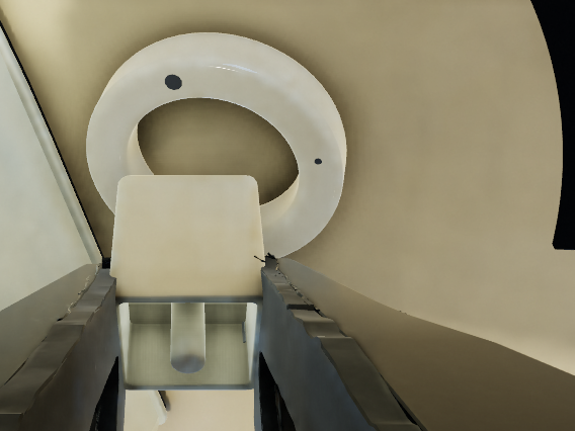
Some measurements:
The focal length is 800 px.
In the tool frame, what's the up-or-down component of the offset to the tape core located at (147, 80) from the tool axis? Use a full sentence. Viewed through the wrist-mounted camera, the tape core located at (147, 80) is displaced vertically from the gripper's boresight by 2.4 centimetres up.
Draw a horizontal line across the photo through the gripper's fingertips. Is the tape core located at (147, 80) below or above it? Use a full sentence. In the photo, the tape core located at (147, 80) is above the gripper's fingertips.
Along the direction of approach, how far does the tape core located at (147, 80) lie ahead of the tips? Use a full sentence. Looking down the gripper's axis, the fingertips are behind the tape core located at (147, 80) by 1.8 centimetres.
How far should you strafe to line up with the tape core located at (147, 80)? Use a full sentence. Measured left/right from the fingertips, the tape core located at (147, 80) sits 0.6 centimetres left.
